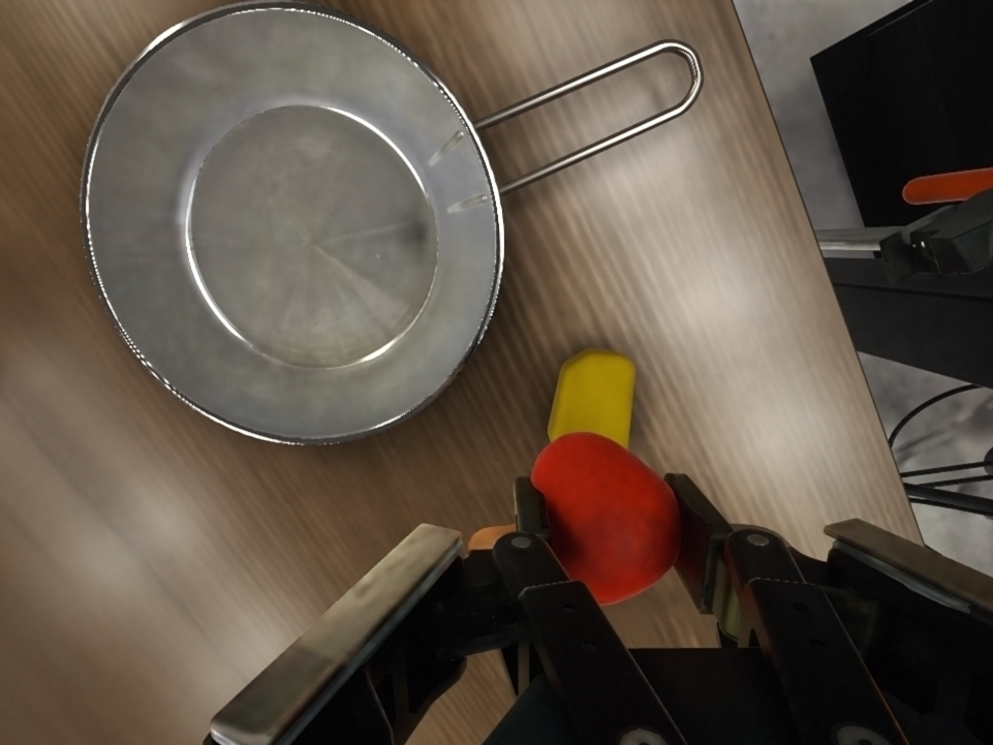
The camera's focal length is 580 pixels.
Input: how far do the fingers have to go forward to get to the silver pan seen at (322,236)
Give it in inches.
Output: 2.4 in
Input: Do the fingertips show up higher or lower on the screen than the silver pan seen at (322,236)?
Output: lower
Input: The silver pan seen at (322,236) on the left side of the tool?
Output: yes
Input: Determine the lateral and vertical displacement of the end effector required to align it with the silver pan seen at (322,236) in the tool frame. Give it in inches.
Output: 3.7 in left, 3.0 in up
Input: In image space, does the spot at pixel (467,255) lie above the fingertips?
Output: yes
